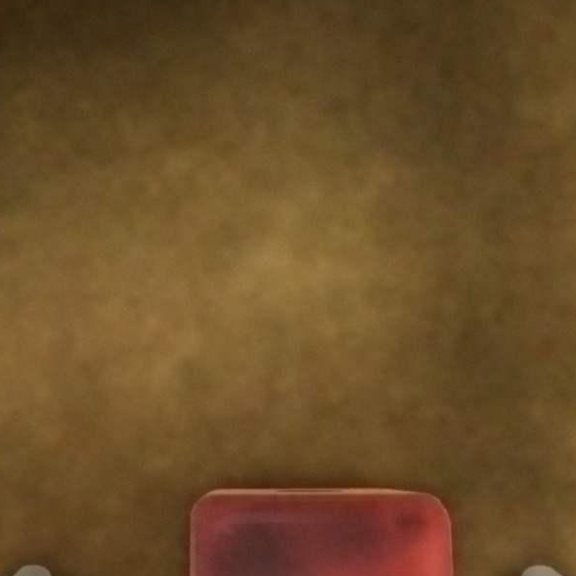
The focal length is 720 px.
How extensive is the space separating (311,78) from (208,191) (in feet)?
0.094

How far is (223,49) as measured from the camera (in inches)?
5.51

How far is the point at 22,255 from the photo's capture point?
128mm

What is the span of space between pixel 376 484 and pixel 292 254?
0.140 ft

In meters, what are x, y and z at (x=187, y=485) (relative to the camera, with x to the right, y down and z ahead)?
(-0.017, 0.034, 0.120)

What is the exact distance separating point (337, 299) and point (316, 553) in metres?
0.053

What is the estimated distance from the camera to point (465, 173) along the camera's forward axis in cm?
13.7

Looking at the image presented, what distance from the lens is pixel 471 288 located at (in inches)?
5.18

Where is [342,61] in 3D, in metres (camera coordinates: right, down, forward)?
(0.010, -0.042, 0.141)

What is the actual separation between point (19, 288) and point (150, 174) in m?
0.031

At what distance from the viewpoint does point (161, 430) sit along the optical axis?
12.2 centimetres

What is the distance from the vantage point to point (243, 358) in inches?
4.95

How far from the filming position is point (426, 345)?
12.8cm

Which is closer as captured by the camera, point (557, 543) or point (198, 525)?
point (198, 525)

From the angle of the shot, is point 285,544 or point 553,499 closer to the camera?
point 285,544

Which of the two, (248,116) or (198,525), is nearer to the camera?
(198,525)

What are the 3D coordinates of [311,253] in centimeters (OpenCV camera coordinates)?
(0.4, -0.6, 13.1)

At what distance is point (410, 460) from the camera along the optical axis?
123 millimetres

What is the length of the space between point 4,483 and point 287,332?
5.5cm

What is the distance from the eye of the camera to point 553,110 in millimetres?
141

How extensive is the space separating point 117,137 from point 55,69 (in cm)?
1.8
